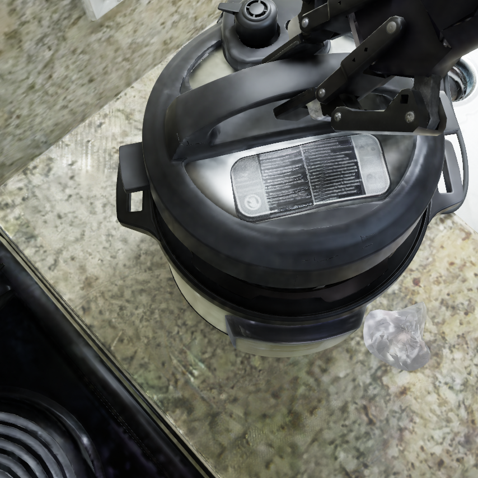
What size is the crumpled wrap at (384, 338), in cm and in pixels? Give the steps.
Actual size ≈ 6.3 cm
Edges: (364, 340), (423, 335)
Size in pixels = √((423 - 364)² + (340 - 335)²) = 59 px
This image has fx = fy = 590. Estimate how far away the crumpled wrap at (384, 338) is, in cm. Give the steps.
Distance = focal length × actual size / size in pixels = 590 × 6.3 / 59 = 63.0 cm
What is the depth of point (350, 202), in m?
0.39
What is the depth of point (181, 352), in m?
0.62
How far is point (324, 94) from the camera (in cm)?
34.0
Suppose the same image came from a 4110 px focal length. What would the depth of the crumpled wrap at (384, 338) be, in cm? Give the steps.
Distance = focal length × actual size / size in pixels = 4110 × 6.3 / 59 = 438.9 cm
